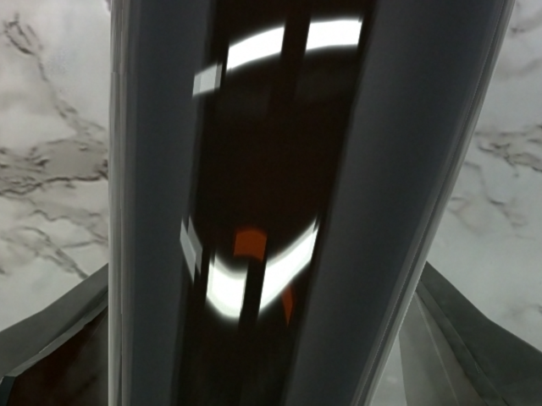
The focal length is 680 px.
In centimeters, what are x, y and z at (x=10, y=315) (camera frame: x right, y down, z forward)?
(-8.8, 3.8, 23.0)

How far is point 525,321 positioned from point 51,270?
0.517ft

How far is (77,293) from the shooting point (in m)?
0.118

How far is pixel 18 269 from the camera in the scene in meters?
0.228

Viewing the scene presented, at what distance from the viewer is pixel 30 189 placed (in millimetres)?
224

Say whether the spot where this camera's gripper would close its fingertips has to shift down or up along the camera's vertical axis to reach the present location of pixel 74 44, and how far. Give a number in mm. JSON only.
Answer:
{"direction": "up", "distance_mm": 57}

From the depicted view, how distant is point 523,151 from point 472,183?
0.74 inches

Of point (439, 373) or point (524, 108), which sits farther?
point (524, 108)

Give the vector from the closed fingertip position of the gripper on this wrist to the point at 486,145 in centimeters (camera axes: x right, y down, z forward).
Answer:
(6.8, -2.5, 7.4)

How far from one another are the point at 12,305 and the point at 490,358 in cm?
18.0

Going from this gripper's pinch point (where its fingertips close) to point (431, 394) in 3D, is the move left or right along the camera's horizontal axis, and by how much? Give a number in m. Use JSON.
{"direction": "right", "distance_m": 0.026}

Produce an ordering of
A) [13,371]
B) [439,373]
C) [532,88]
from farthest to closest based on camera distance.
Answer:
[532,88] > [439,373] > [13,371]

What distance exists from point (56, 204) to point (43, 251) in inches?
0.66

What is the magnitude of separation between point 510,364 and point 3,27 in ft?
0.617

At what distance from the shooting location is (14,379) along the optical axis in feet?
0.271

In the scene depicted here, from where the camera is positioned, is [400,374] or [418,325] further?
[400,374]

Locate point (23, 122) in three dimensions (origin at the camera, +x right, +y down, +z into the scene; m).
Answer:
(-0.080, -0.026, 0.221)

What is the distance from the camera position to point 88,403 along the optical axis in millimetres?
110

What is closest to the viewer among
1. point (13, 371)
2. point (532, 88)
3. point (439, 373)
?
point (13, 371)

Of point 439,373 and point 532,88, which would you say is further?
point 532,88

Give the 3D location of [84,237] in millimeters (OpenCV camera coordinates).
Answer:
(-62, 11, 225)

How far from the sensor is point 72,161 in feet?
0.728

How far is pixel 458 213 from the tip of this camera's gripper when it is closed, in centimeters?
9.8

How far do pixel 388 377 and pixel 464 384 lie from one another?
143 mm

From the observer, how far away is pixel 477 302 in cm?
22.3

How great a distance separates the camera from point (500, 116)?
0.703ft

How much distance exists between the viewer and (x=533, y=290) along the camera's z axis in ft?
0.727
